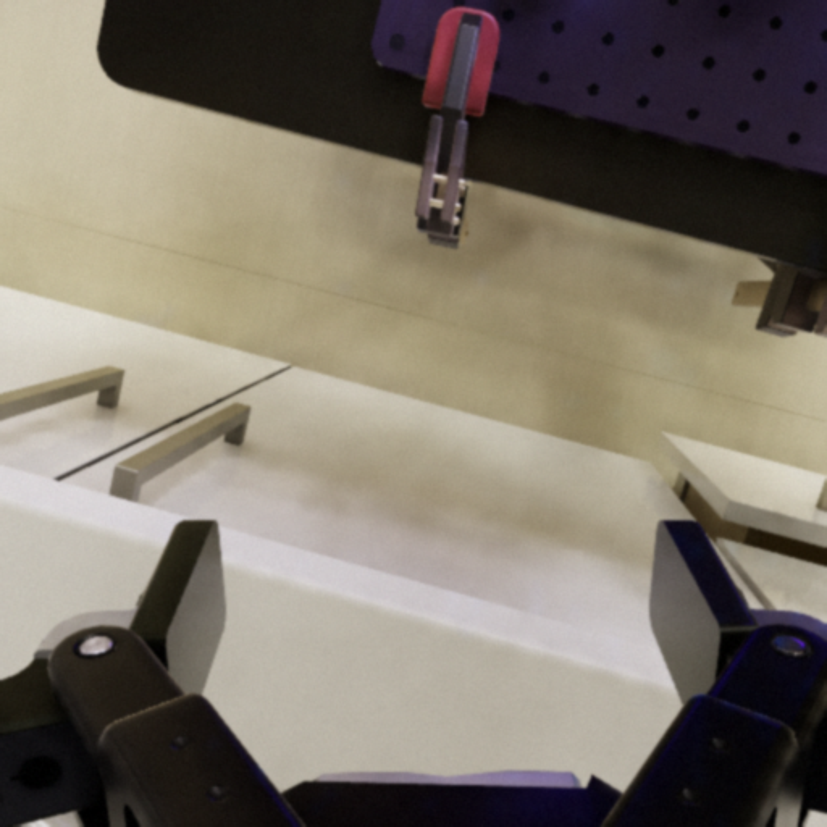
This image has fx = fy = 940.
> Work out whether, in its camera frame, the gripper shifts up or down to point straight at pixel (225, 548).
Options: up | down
down
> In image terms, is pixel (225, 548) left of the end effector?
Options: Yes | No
Yes
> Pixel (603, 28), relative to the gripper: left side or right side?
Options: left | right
right
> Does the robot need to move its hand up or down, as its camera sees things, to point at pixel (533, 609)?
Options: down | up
down
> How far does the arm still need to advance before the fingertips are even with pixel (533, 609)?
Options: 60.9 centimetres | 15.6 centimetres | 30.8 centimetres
30.8 centimetres
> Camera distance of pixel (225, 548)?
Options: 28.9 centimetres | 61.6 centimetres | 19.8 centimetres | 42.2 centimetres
42.2 centimetres
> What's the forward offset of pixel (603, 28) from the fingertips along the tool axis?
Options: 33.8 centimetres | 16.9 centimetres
33.8 centimetres
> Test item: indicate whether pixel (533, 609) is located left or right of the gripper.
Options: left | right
right
